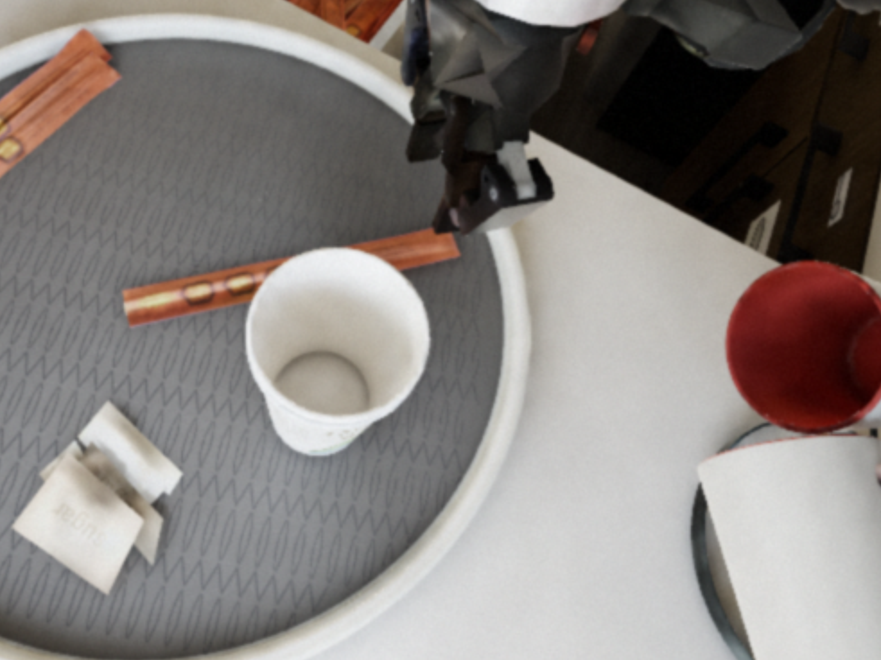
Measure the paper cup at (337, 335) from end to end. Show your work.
Actual size ≈ 8.6 cm
Edge pixels: (273, 270), (401, 399)
Size in the image = √((401 - 273)² + (399 - 270)²) = 182 px
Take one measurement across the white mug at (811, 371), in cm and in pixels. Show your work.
Actual size ≈ 8.8 cm
Edge pixels: (805, 433), (823, 261)
Size in the image = √((823 - 805)² + (433 - 261)²) = 173 px
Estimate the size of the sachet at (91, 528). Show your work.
Actual size ≈ 6.1 cm
Edge pixels: (39, 489), (127, 555)
Size in the image = √((127 - 39)² + (555 - 489)²) = 110 px
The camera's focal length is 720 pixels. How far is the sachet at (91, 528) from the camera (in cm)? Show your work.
Distance from the camera = focal length × actual size / size in the image = 720 × 6.1 / 110 = 39.9 cm
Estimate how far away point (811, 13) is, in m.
1.295
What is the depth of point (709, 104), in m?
1.543
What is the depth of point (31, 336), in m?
0.436
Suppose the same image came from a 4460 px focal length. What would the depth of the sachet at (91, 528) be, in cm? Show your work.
Distance from the camera = focal length × actual size / size in the image = 4460 × 6.1 / 110 = 247.3 cm
